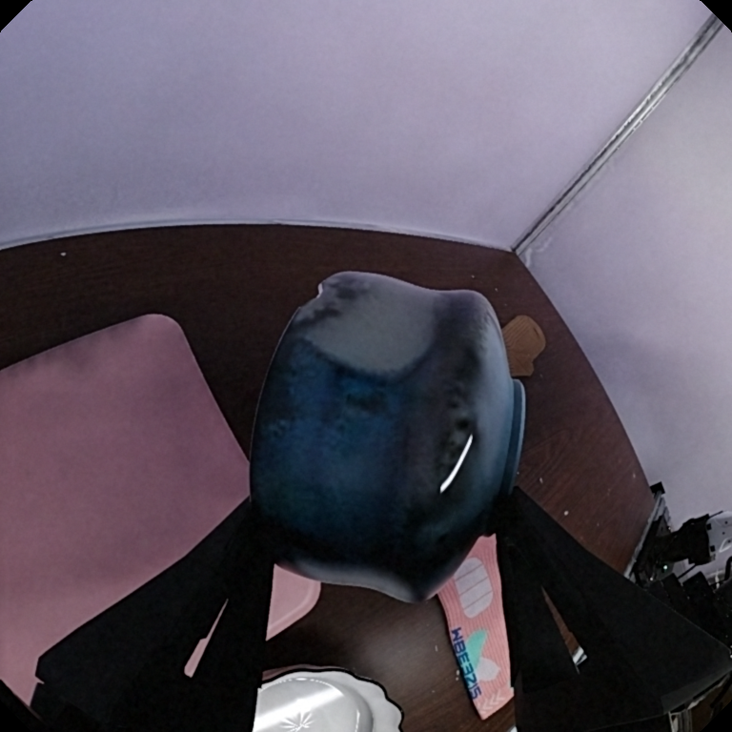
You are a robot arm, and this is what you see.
Query: Checking: how far is point x=534, y=144 from my camera right now? I need it in cm. Roughly is fine. Say it as you would aloud.
Result: Fifty centimetres
Query: Checking: how far is point x=571, y=389 from my camera right now? I need it in cm. Roughly is fine. Say it as you would aloud.
Result: Fifty-six centimetres
Query: Checking: how far is point x=48, y=496 from my camera right now? I need it in cm. Roughly is fine. Say it as you would aloud.
Result: Twelve centimetres
Query: Checking: how far is point x=335, y=306 from my camera right now? I need it in cm. Roughly is fine. Say it as you would aloud.
Result: Eight centimetres
Query: Checking: how far is point x=515, y=238 from my camera right now? I need it in cm. Roughly is fine. Say it as you would aloud.
Result: Seventy-nine centimetres
Query: Checking: how far is point x=510, y=150 from my camera right now? I need it in cm. Roughly is fine. Say it as you would aloud.
Result: Fifty centimetres
